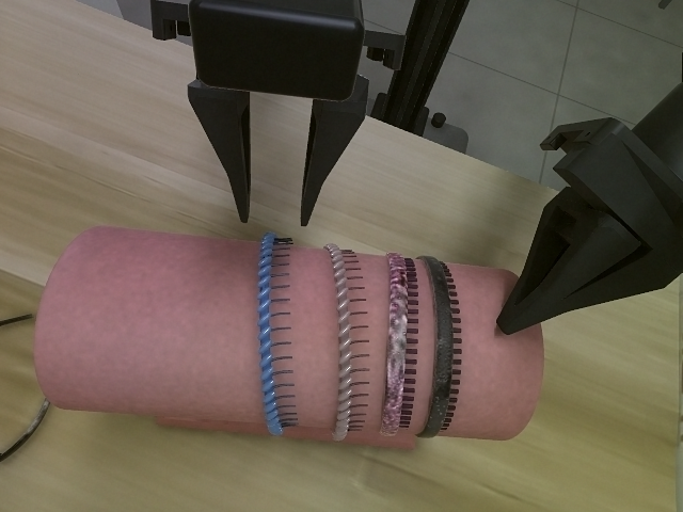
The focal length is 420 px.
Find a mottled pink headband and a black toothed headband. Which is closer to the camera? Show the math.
Mottled pink headband: at (399, 268), depth ~ 24.7 cm
Black toothed headband: at (445, 366), depth ~ 22.3 cm
Depths: 22.3 < 24.7
Closer: black toothed headband
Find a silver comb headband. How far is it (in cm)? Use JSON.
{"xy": [343, 335], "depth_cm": 22.0}
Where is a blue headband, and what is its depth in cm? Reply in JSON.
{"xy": [272, 420], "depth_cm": 23.0}
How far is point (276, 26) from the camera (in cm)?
9.7
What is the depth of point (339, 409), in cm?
22.5
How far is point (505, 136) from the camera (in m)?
1.568
